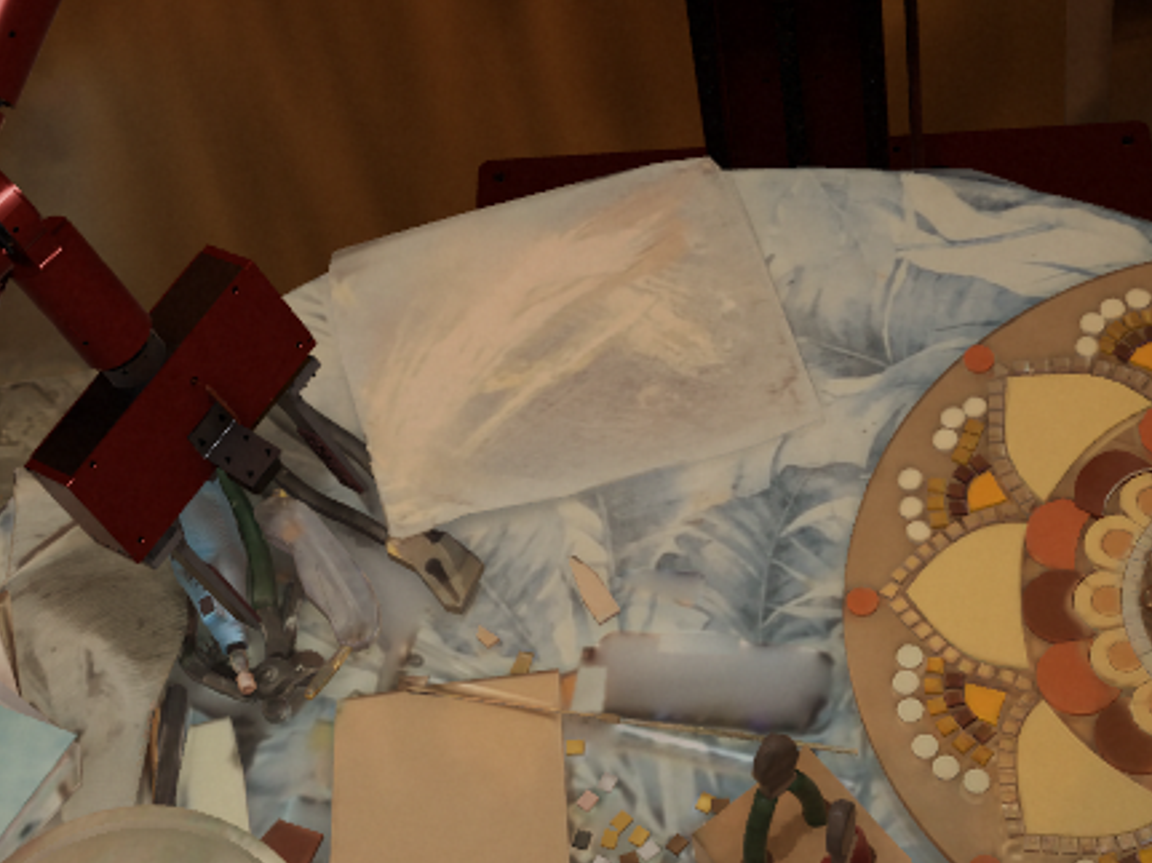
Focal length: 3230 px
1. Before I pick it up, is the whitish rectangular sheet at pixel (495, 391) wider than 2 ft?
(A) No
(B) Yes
A
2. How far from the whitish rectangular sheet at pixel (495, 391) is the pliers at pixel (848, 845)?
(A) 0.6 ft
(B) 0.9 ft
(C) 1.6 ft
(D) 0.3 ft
C
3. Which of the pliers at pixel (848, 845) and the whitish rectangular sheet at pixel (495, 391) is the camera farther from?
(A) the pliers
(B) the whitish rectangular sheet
B
